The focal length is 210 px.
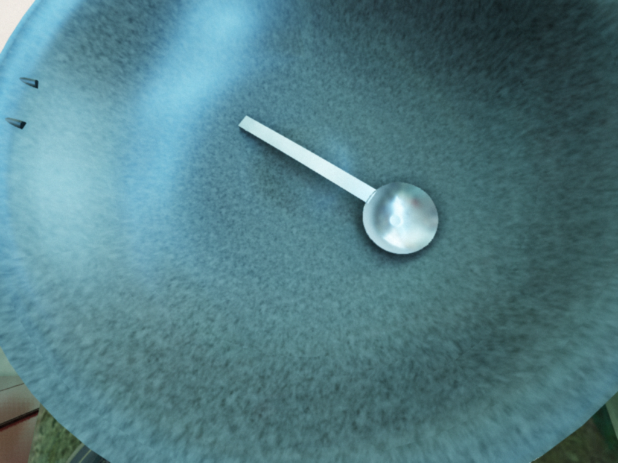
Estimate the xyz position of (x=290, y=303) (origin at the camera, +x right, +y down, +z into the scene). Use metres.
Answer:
(-0.014, 0.053, 0.158)

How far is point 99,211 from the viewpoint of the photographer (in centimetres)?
15.2

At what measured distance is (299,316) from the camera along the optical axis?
0.152m

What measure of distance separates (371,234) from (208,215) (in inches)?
5.38

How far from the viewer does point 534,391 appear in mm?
87

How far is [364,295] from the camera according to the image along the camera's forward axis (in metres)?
0.155

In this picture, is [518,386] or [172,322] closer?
[518,386]

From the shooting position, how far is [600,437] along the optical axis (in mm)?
185

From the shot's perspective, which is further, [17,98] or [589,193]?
[17,98]

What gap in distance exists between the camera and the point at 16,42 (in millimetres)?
134

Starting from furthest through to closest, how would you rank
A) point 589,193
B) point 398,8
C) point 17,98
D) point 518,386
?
point 398,8
point 17,98
point 589,193
point 518,386

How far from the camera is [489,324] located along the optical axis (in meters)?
0.114

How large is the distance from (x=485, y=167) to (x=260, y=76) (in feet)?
0.685

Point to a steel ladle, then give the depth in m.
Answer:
[410,212], 0.168 m

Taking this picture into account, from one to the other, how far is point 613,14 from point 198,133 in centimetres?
27.8

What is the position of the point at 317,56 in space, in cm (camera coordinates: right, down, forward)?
(0.8, -16.5, 20.3)

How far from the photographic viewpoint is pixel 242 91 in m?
0.206

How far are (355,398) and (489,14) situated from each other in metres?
0.263
